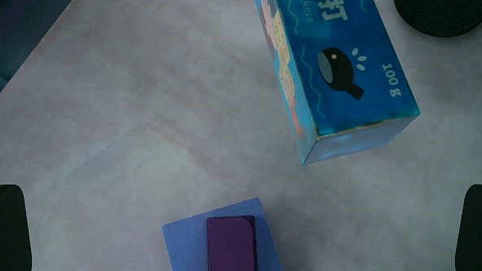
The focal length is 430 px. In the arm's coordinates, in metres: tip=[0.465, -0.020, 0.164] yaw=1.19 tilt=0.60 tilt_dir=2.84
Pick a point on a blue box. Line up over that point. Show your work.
Blue box: pixel (348, 97)
Going straight down, the gripper lands at: (245, 249)
Gap right in the picture ≈ 0.051 m
Gap up in the picture ≈ 0.067 m
Picture right, in the arm's axes = (cos(yaw), sin(yaw)) = (cos(1.19), sin(1.19)) = (0.372, 0.928)
Picture up, in the arm's axes = (-sin(yaw), cos(yaw)) = (-0.928, 0.372)
Move = gap right · picture right + gap up · picture up = 0.051 · (0.372, 0.928) + 0.067 · (-0.928, 0.372) = (-0.043, 0.072) m
Target = tip + move = (0.465, -0.020) + (-0.043, 0.072) = (0.422, 0.052) m
Distance to move = √((-0.043)² + 0.072²) = 0.084 m
Already lined up (within 0.02 m)? 0.084 ≥ 0.02, so no
